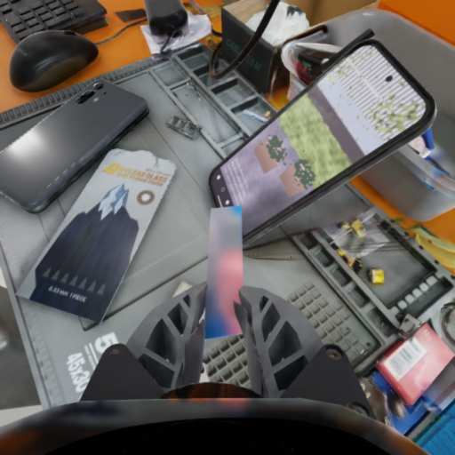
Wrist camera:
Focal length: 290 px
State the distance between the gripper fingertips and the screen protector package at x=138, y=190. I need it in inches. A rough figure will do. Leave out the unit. 6
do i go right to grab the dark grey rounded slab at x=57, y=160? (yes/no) No.
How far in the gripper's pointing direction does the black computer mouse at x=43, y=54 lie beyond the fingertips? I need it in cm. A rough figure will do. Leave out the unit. 26
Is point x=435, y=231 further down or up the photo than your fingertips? Up.
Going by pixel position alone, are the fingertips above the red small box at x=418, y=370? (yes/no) Yes.
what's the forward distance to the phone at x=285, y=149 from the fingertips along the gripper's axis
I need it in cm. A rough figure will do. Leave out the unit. 10
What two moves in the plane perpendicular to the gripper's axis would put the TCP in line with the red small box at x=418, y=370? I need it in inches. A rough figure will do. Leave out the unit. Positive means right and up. 5, -3
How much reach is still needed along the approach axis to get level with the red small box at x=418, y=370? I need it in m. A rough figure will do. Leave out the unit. 0.01
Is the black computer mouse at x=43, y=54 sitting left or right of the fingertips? left
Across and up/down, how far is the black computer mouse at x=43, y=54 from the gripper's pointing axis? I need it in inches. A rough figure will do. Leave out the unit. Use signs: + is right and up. -8, 6
